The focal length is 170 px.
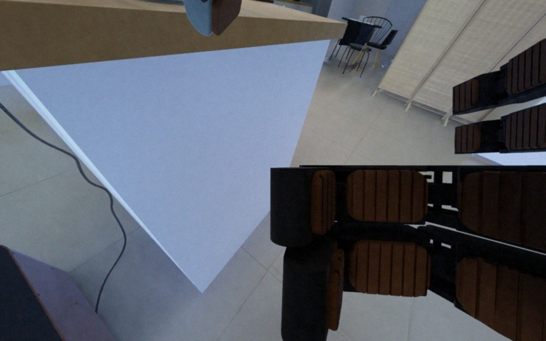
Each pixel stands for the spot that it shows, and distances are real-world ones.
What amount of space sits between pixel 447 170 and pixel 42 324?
710 mm

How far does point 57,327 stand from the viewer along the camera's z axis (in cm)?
37.0

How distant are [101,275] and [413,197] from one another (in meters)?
1.003

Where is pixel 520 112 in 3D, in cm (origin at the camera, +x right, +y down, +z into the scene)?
(11.6, -2.7, 8.2)

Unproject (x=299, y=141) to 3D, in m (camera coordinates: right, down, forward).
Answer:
(0.225, -0.243, 1.486)

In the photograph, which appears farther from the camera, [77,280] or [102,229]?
[102,229]

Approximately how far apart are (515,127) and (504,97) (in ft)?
0.111

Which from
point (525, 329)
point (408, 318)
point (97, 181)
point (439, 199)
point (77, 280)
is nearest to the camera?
point (525, 329)

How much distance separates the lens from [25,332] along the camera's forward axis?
35.9 centimetres

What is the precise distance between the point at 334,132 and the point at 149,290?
66.55 inches

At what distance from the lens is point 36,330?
0.363 m

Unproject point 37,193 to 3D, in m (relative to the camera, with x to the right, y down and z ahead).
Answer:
(-1.132, 0.109, 0.836)

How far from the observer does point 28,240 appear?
701 millimetres

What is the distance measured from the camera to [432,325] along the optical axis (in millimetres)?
721

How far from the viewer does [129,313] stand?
1.978 feet

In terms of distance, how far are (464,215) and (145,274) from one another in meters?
0.933

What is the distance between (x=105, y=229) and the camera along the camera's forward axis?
2.541ft

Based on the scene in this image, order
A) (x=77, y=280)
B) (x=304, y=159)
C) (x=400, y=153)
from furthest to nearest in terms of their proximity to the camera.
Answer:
(x=400, y=153), (x=304, y=159), (x=77, y=280)

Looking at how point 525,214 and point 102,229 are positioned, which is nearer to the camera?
point 525,214

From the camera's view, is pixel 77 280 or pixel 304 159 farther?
pixel 304 159

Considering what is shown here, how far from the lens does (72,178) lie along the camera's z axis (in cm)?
91.8

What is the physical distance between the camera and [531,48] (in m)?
0.076

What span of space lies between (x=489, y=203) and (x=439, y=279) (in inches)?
1.39
